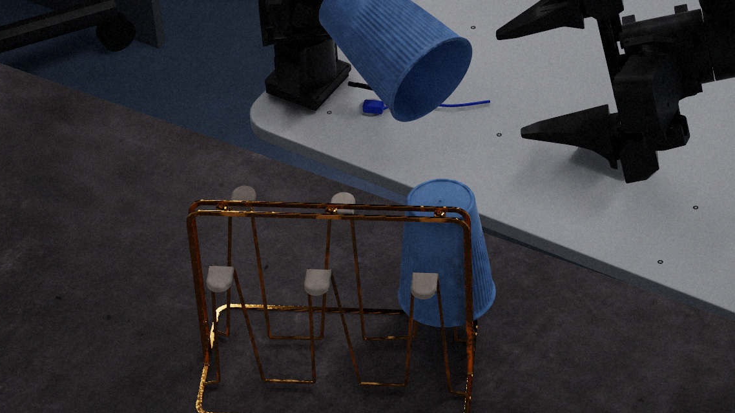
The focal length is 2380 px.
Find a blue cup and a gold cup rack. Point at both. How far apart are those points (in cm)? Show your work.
Blue cup: at (431, 71), depth ~ 189.8 cm
Gold cup rack: at (217, 284), depth ~ 195.0 cm
Gap across the image ~ 24.3 cm
Depth gap = 195.0 - 189.8 = 5.2 cm
Straight-line distance = sqrt(gap across the image**2 + depth gap**2) = sqrt(24.3**2 + 5.2**2) = 24.9 cm
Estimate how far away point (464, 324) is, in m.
2.041
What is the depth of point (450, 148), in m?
2.284
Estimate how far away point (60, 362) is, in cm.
210.3
